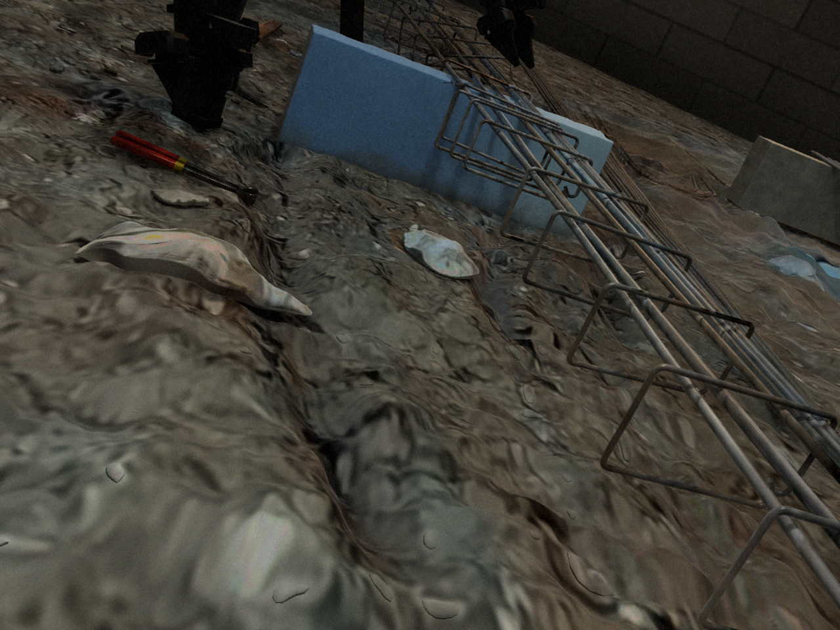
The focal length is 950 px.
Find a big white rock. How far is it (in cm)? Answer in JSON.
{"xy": [426, 246], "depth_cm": 141.6}
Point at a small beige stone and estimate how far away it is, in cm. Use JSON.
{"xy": [184, 197], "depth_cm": 124.4}
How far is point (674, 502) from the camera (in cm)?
107.1
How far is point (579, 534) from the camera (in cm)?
91.2
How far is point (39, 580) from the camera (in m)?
0.592
